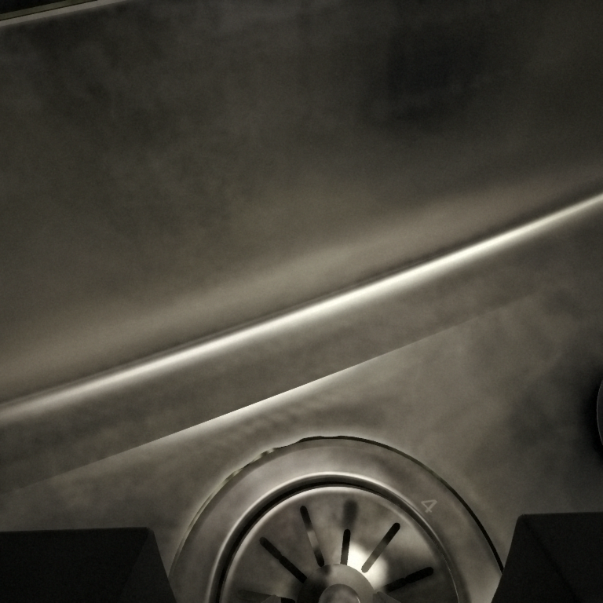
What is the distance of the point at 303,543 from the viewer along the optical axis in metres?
0.185

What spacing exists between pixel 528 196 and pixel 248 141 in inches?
5.57

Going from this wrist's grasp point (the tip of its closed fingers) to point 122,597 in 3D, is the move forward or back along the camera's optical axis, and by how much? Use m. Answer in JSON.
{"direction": "back", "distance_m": 0.100}

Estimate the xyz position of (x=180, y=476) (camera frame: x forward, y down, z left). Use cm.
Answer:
(18.7, 6.7, 4.6)

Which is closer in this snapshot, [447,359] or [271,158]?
[271,158]

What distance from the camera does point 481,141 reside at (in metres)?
0.184

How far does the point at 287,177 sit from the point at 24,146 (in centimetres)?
7.6

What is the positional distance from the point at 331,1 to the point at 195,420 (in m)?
0.152

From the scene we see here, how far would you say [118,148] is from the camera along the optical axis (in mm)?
135

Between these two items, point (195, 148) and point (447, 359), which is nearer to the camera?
point (195, 148)

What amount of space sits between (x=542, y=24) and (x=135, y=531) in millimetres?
182

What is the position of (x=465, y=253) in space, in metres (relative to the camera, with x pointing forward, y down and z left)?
(0.229, -0.022, -0.077)

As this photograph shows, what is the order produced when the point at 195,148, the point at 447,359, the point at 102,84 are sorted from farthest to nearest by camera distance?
the point at 447,359 > the point at 195,148 > the point at 102,84

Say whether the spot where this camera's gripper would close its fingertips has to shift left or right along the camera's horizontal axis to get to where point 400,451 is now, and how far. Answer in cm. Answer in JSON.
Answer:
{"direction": "right", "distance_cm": 3.1}

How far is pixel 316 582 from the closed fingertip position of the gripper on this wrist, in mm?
46

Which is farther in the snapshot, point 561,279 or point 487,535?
point 561,279

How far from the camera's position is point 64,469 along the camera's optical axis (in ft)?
0.611

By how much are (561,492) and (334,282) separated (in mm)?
118

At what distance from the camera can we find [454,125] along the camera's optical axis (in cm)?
17.3

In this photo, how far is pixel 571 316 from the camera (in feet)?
0.711

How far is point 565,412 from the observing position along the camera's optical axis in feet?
0.642

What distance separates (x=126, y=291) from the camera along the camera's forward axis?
0.567 feet

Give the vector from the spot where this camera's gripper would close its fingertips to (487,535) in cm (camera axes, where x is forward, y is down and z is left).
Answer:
(3.3, -0.5, -5.9)

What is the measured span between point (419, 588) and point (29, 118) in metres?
0.192

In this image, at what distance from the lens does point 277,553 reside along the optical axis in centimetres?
18.2

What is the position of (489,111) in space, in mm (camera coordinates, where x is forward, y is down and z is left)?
(175, -68, -67)

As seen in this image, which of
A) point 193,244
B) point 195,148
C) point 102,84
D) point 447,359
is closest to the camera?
point 102,84
